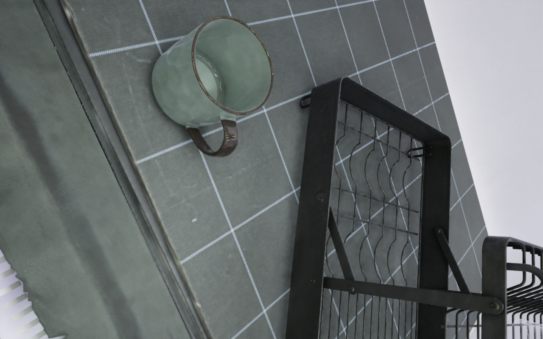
What depth would a depth sensor at the camera report for point (62, 165) (centimetres)? 33.9 centimeters
Camera distance of point (430, 63) (centimetres)? 81.0 centimeters
Find the depth of the grey green cup at (196, 92). Use centimetres. 34.5 centimeters
What is the Euclidean distance between the grey green cup at (196, 92) and the black wire dish rack at (494, 320) (centimetres)? 29.9 centimeters
At what distance from the camera does point (203, 11) appear (centimetres)? 45.4 centimeters
I want to know how far the black wire dish rack at (494, 320) is from the camera. Use centimetres. 31.0 centimeters
